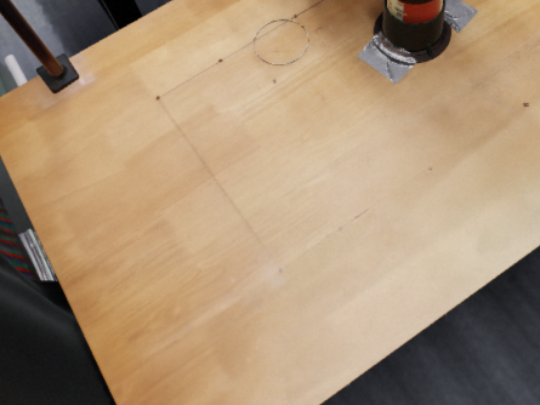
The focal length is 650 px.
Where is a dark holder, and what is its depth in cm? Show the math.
Pixel: (422, 36)
Edges: (374, 26), (451, 29)
Span in the image = sqrt((451 - 374)^2 + (29 - 26)^2) = 77 px
Actual span ≈ 10.6 cm
Depth = focal length * actual span / span in the image = 650 * 10.6 / 77 = 89.5 cm
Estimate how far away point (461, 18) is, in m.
0.904
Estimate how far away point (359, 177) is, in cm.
80.7
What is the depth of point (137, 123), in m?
0.881
